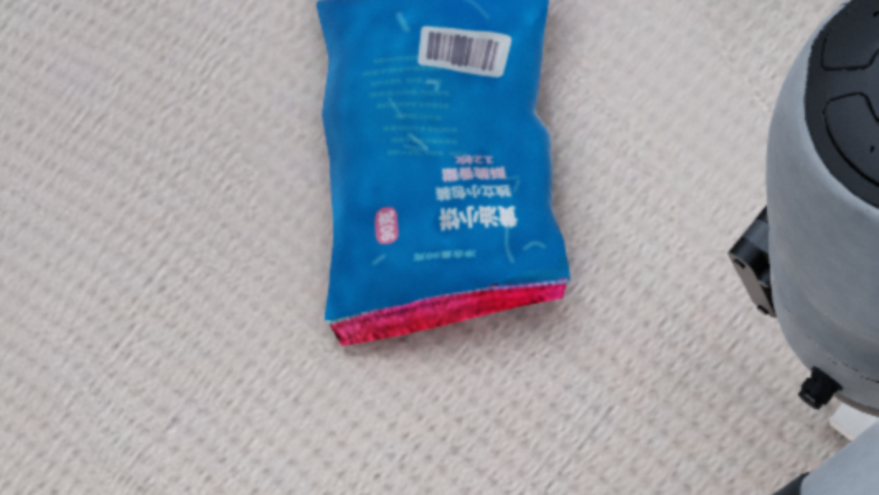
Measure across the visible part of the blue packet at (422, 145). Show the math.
Real size ~ 10.7 cm
Endpoints: (328, 151), (550, 139)
Apparent size = sqrt((550 - 328)**2 + (151 - 139)**2) = 222 px
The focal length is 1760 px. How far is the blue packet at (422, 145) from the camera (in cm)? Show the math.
Distance from the camera = focal length * real size / apparent size = 1760 * 10.7 / 222 = 84.8 cm
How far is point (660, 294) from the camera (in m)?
0.828
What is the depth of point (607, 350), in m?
0.827
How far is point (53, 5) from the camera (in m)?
0.954
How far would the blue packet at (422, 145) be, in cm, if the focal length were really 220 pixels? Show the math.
Distance from the camera = focal length * real size / apparent size = 220 * 10.7 / 222 = 10.6 cm
